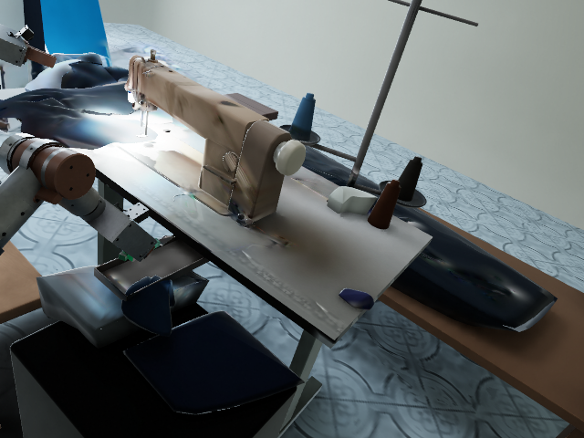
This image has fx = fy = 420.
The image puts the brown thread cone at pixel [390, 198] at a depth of 1038 millimeters.
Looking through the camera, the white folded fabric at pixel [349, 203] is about 1096 millimeters away.
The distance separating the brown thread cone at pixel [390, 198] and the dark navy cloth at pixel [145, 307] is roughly 628 millimeters.
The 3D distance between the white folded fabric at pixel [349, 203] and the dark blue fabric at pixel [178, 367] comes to 601 millimeters.
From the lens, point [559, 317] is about 1554 millimeters away.
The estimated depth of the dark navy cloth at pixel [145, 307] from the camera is 714 millimeters.
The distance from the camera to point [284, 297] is 769 millimeters.
